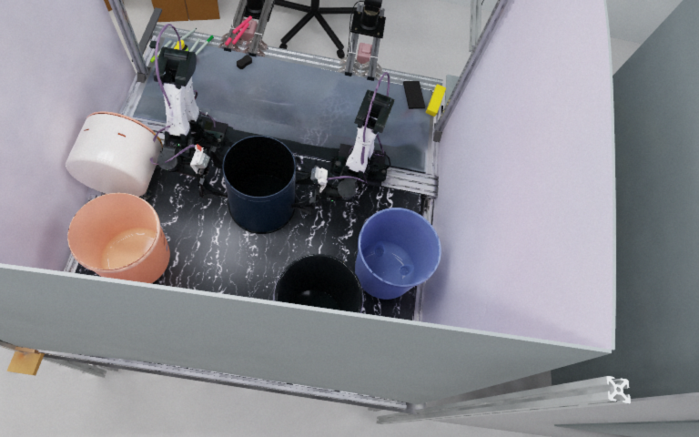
Input: Which is closer: the dark blue bucket located at (x=269, y=202), the black block located at (x=413, y=104)?
Output: The dark blue bucket is the nearer one.
Input: Is the orange bucket located at (x=130, y=240) or is the yellow block located at (x=435, y=96) the farther one from the camera?
Output: The yellow block is farther.
Input: Given point (x=184, y=295) and point (x=69, y=322), return the one closer to the camera.
Output: That would be point (x=184, y=295).
